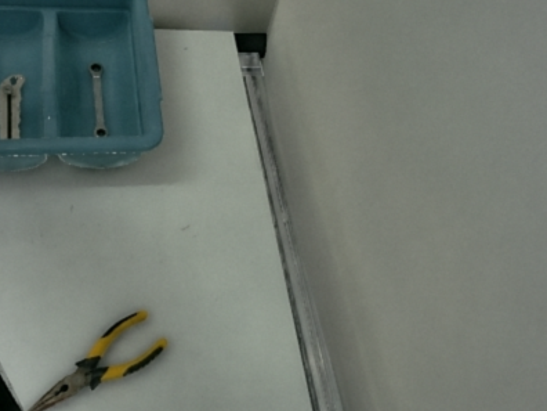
Along the camera's viewing axis, the silver utility knife at pixel (8, 96) is 75.5 centimetres out.
Along the camera's viewing axis, the small silver wrench at pixel (98, 76) is 80.6 centimetres out.
The depth gap between the spot at (334, 64) and the farther spot at (120, 169) is 11.4 centimetres.
The Euclidean distance from the silver utility knife at pixel (8, 96) to the spot at (334, 64) measures 45.7 centimetres.
The spot at (344, 410) lies at roughly 67.7 centimetres from the camera.
The spot at (57, 104) sits 70.8 centimetres from the camera.
In the comparison between the spot at (355, 289) and the spot at (404, 76), the closer to the camera is the spot at (404, 76).
From the lens, the spot at (97, 44) is about 84.7 centimetres away.
